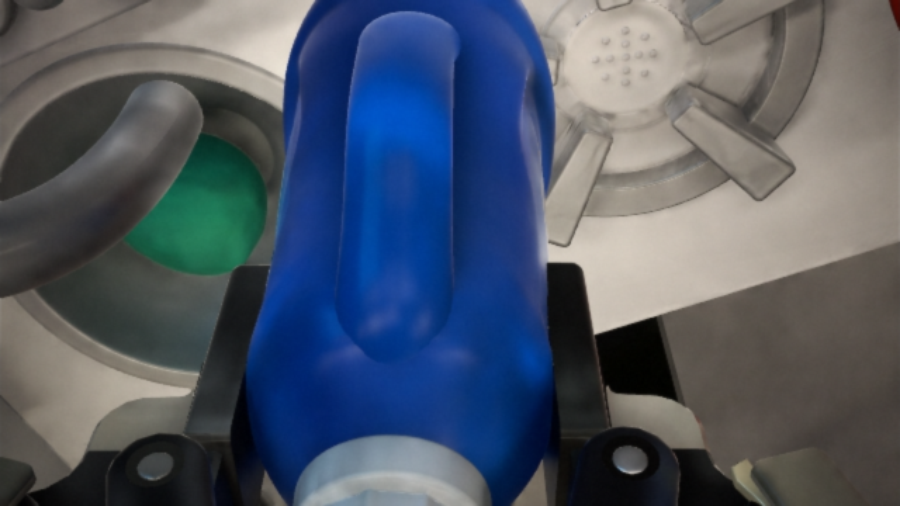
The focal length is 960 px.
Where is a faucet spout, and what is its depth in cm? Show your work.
Position in the image: (55, 246)
Edge pixels: (71, 165), (127, 233)
Apparent span = sqrt((127 - 71)**2 + (233 - 165)**2) = 88 px
Real span ~ 1.9 cm
Depth = focal length * real span / apparent span = 960 * 1.9 / 88 = 20.7 cm
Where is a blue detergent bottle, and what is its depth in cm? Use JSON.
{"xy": [426, 291], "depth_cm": 11.6}
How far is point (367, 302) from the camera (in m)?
0.12
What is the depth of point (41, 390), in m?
0.43
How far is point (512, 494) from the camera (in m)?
0.13
